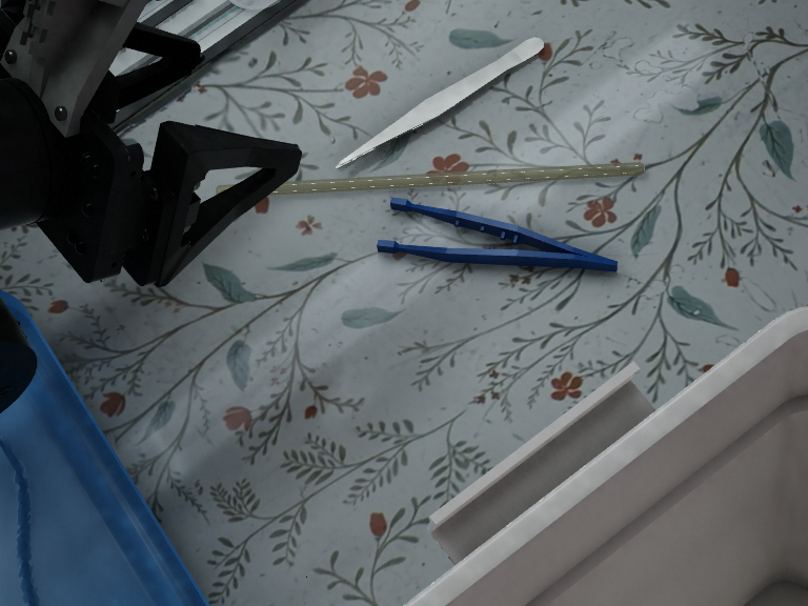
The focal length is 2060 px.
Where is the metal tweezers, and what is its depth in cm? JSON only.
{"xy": [485, 75], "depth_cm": 96.6}
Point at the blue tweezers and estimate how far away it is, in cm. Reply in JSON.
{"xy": [554, 254], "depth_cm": 91.3}
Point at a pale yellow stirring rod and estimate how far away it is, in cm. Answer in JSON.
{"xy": [629, 166], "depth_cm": 93.4}
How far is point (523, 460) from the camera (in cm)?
70.8
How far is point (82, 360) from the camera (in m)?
0.92
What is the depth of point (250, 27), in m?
0.99
